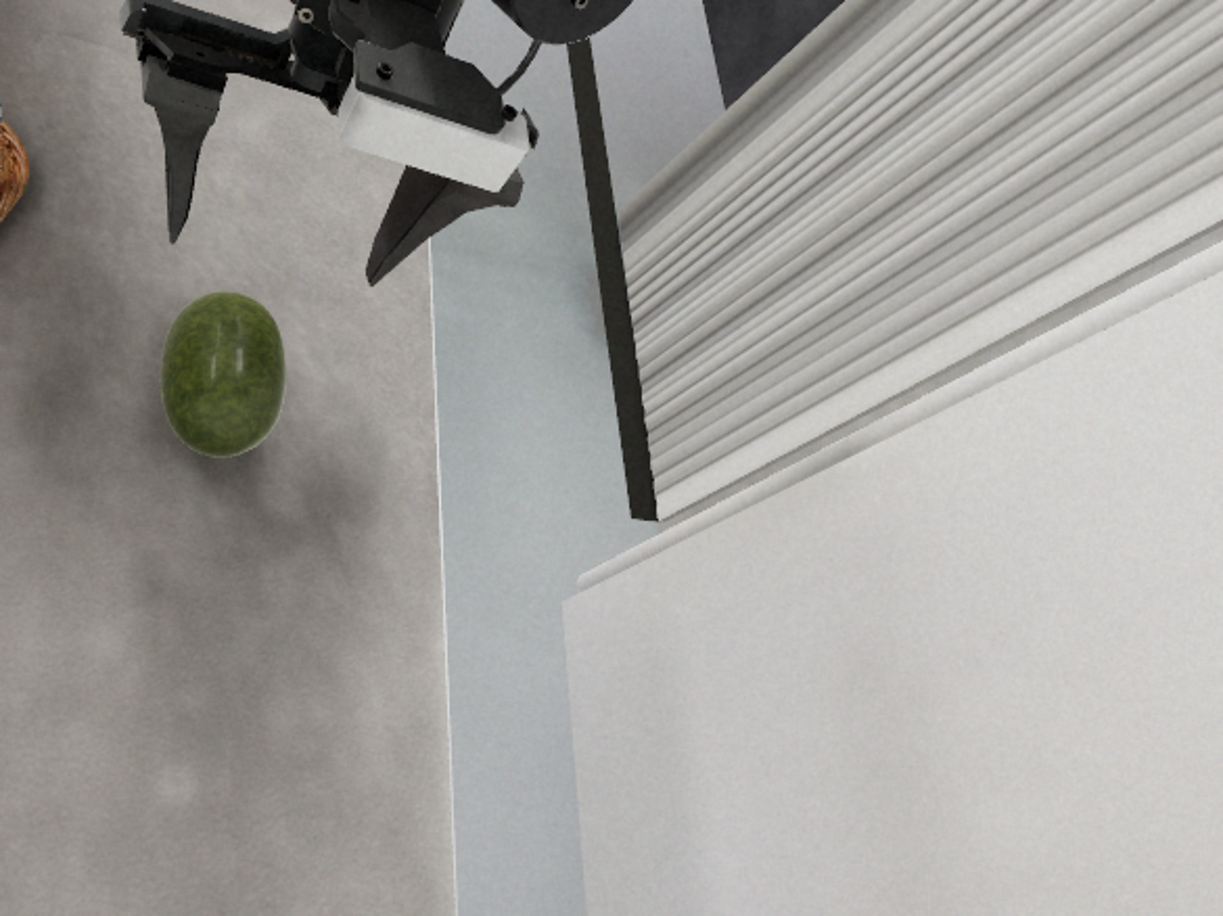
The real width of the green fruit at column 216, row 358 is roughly 6 cm.
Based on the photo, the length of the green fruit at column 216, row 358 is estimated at 8 cm.
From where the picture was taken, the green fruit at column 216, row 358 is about 51 cm away.
